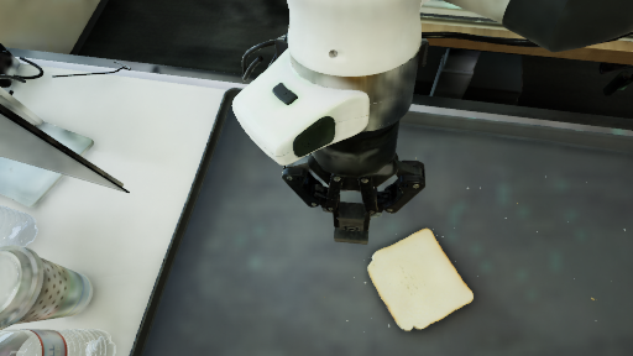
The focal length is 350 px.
Depth reading at the bread slice near (x=396, y=267) (mm)? Say it as you would aloud.
four hundred fifty-four millimetres
Say the depth of the surface at (x=68, y=140). (Unit: mm) Say it as you would aloud.
five hundred ninety-three millimetres
Of the two, the paper cup near (x=67, y=286) and the surface at (x=458, y=35), which is closest to the camera?
the surface at (x=458, y=35)
How far back from the lens is the black block near (x=351, y=231) (mm)? Say it as you would aloud.
four hundred twenty-six millimetres
Tell me the distance between the camera and the surface at (x=543, y=235). (Unit: mm) Say it as you would aloud.
four hundred sixty-two millimetres
